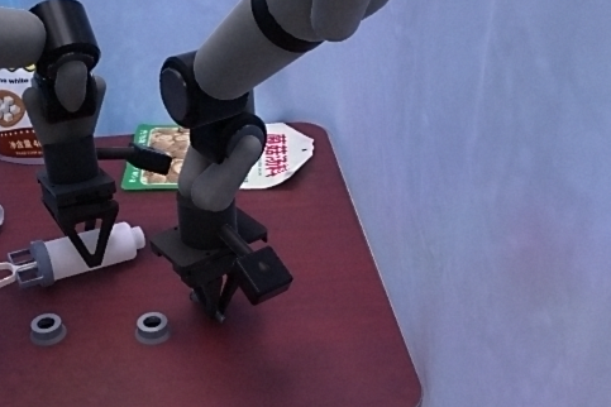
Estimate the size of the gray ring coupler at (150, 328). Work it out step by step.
Real size ≈ 3.7 cm
Opposite edges: (136, 328), (172, 328)
Size in pixels = 172 − 136 = 36 px
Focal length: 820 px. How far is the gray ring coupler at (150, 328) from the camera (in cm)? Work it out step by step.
Distance = focal length × real size ÷ size in pixels = 820 × 3.7 ÷ 36 = 84.3 cm
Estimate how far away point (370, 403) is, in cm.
74.4
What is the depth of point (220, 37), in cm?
62.1
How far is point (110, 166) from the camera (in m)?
1.144
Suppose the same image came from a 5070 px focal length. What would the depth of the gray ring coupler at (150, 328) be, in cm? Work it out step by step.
Distance = focal length × real size ÷ size in pixels = 5070 × 3.7 ÷ 36 = 521.1 cm
